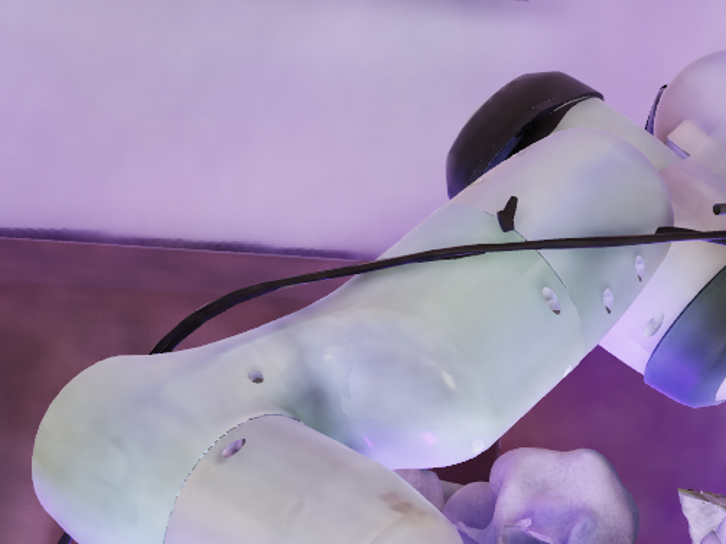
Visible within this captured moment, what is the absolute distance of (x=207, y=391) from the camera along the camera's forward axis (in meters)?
1.82

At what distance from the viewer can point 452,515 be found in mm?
2740

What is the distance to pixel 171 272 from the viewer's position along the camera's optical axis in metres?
2.89

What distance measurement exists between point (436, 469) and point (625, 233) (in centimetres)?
102.3

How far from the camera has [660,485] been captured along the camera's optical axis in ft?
10.36

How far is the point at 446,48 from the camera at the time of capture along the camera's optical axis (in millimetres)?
2952

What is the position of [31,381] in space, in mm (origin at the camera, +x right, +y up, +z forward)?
(-251, -83, 2793)

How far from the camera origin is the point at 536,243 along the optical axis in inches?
73.10

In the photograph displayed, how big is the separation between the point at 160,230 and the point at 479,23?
30.5 cm

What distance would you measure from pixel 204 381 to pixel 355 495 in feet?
0.40

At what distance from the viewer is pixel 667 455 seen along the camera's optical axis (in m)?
3.15

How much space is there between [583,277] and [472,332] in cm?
7.4

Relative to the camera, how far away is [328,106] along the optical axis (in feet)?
9.67

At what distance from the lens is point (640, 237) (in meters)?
1.88

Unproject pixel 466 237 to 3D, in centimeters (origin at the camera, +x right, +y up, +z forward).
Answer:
(5.3, 1.8, 186.0)

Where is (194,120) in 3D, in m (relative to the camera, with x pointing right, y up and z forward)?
(-0.134, 0.120, 2.923)

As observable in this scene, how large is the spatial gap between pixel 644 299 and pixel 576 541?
0.69 m

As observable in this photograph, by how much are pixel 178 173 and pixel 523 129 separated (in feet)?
3.20
